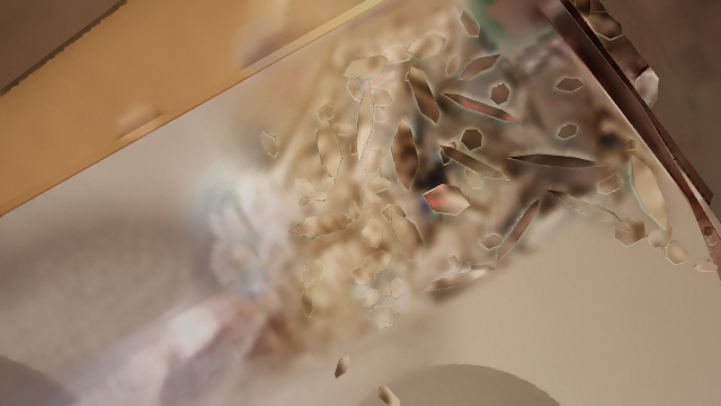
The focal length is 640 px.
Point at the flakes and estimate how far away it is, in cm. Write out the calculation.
Pixel: (326, 144)
Edge pixels: (324, 116), (334, 179)
Apparent size = sqrt((334 - 324)**2 + (179 - 116)**2) = 64 px
Real size ~ 3.3 cm
Depth = focal length * real size / apparent size = 640 * 3.3 / 64 = 33.0 cm
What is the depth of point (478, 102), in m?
0.33
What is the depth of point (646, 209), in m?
0.32
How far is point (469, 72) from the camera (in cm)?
32.5
